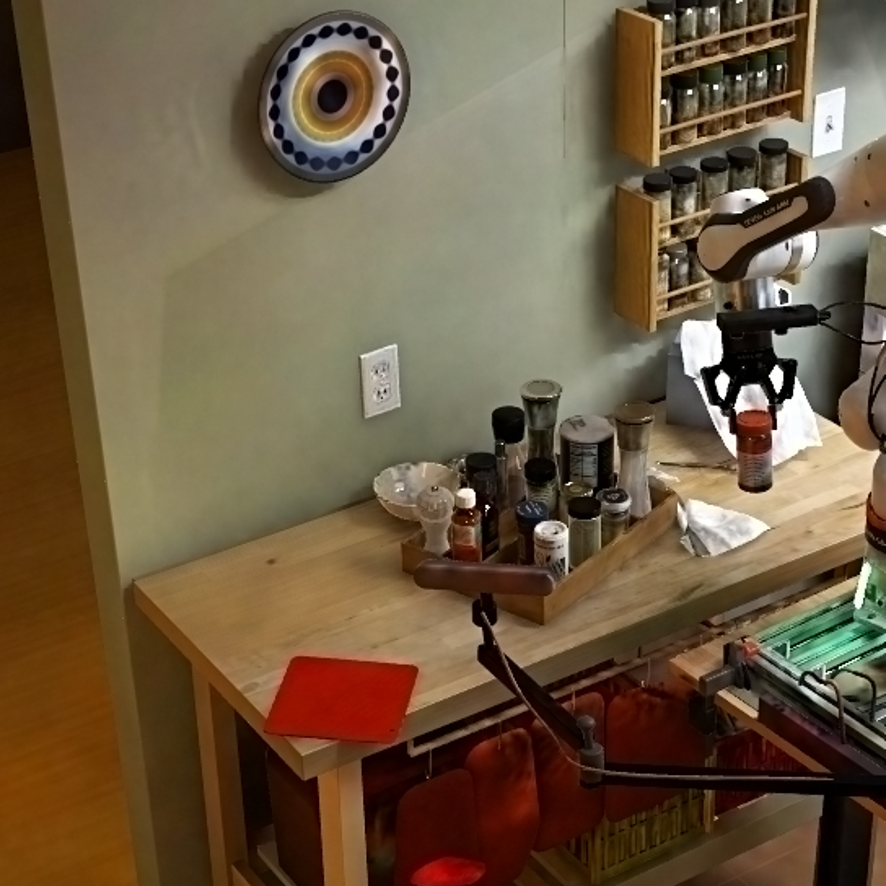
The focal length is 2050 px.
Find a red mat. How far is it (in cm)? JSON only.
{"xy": [368, 697], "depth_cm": 284.4}
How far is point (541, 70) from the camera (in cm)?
314.7
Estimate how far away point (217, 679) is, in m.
2.942
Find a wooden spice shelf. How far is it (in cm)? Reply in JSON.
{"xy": [640, 253], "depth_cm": 331.5}
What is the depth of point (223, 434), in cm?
313.0
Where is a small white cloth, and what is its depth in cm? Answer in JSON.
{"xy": [727, 531], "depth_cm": 317.2}
